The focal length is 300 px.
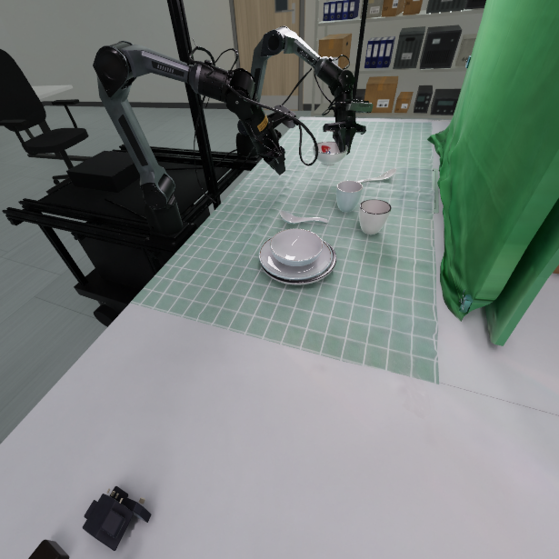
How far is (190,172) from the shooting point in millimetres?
1289

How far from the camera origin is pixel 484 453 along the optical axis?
1.457ft

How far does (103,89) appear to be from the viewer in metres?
0.610

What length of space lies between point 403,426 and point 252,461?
0.778 feet

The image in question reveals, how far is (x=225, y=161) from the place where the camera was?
129.4 centimetres

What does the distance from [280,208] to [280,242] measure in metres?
0.236

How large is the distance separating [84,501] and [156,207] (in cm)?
64.1

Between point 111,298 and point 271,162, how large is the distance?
1080mm

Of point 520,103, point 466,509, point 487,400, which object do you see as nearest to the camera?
point 466,509

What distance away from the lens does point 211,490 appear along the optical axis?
404 mm

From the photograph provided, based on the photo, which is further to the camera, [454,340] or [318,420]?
[454,340]

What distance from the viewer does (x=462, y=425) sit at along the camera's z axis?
0.471 meters

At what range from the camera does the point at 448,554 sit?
36.3 cm

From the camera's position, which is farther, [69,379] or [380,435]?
[69,379]

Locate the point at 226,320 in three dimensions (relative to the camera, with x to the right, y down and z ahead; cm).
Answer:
(-11.8, 8.9, 62.7)

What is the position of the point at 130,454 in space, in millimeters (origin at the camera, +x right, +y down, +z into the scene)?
(-236, 275, 436)

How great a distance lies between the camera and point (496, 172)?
0.607 m
